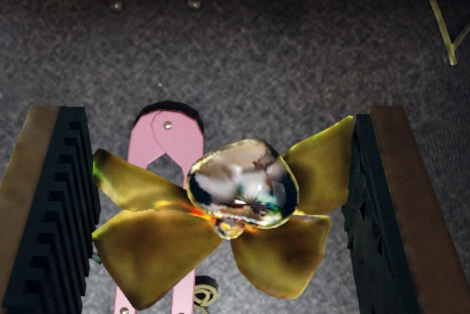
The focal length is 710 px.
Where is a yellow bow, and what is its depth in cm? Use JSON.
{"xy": [149, 247], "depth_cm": 11.9}
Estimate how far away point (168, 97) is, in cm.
20.8
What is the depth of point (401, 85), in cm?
20.9
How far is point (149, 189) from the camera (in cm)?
12.1
